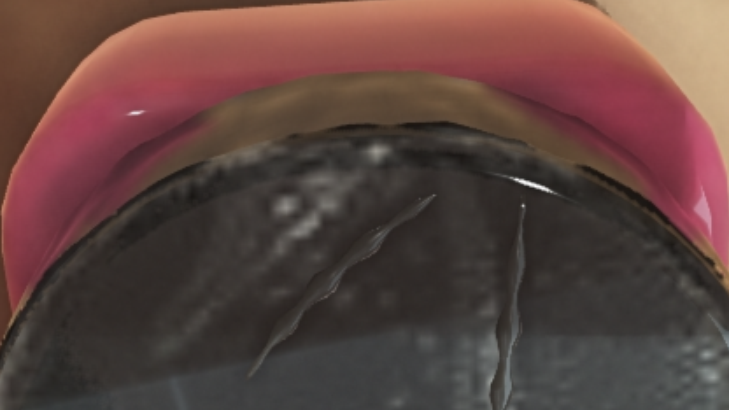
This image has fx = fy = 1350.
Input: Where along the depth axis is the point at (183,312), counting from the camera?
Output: approximately 5.5 in
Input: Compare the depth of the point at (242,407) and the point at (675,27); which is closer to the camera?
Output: the point at (242,407)
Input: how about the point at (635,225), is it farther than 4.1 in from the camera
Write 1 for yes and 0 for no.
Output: 1
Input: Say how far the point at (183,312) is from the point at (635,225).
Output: approximately 1.9 in
